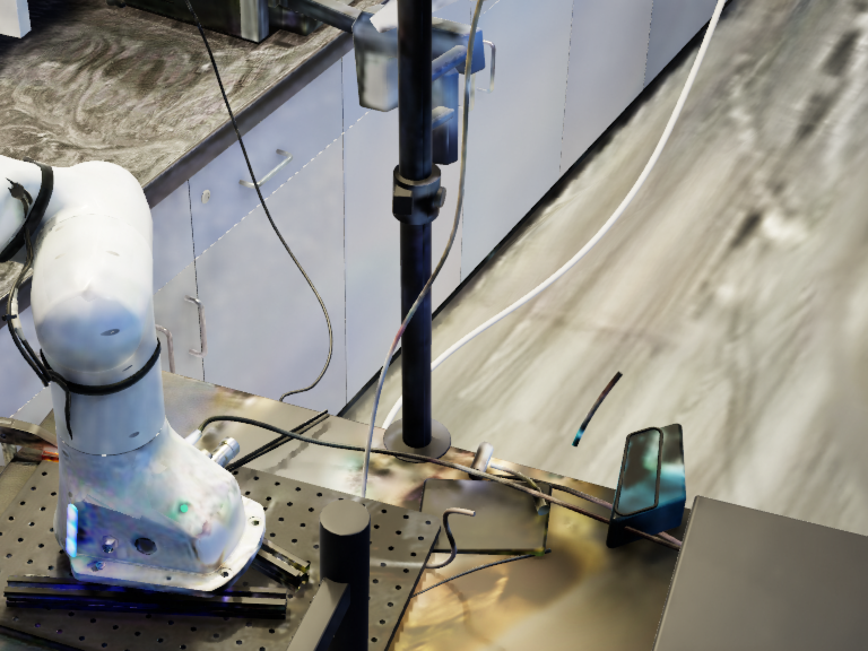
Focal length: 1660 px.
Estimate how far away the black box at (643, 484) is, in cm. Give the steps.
True size ≈ 7.3 cm
Opposite edges: (618, 480), (685, 493)
Size in the image = √((685 − 618)² + (493 − 480)²) = 68 px
Depth = focal length × true size ÷ size in the image = 1660 × 7.3 ÷ 68 = 178.2 cm
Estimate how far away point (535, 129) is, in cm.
347.6
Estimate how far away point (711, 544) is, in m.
1.68
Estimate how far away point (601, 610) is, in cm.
173.3
